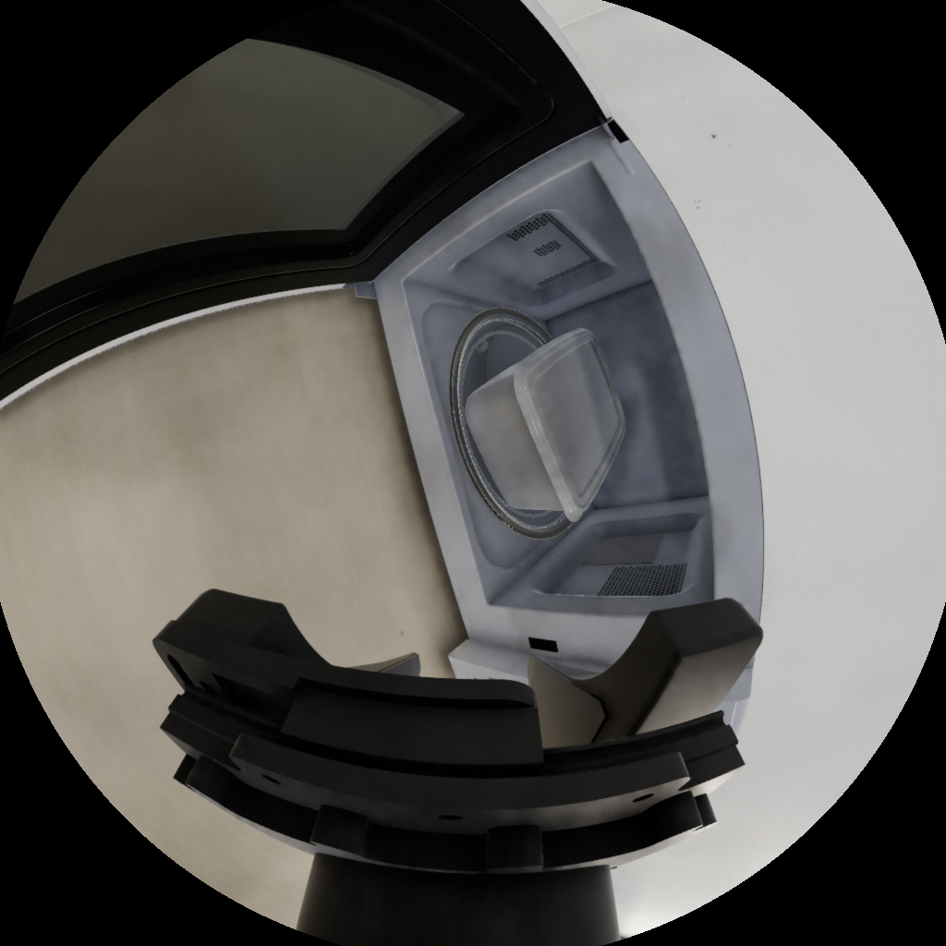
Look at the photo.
<question>The white plastic container lid — how much sideways and how much up or down to line up, in millimeters?</question>
<answer>86 mm to the right; 80 mm up</answer>
<question>How far is the fingertip position from the spot at (450, 171), in millimeters?</question>
<answer>260 mm</answer>
<question>Does reaching the spot at (362, 338) mean moving the hand left or right?</question>
<answer>left</answer>
<question>Tool tip moves 300 mm along its heading. Still short of the white plastic container lid afterwards? Reply YES or NO.</question>
<answer>NO</answer>
<question>How far is the spot at (286, 250) from the end effector fingertips, in millimeters?</question>
<answer>254 mm</answer>
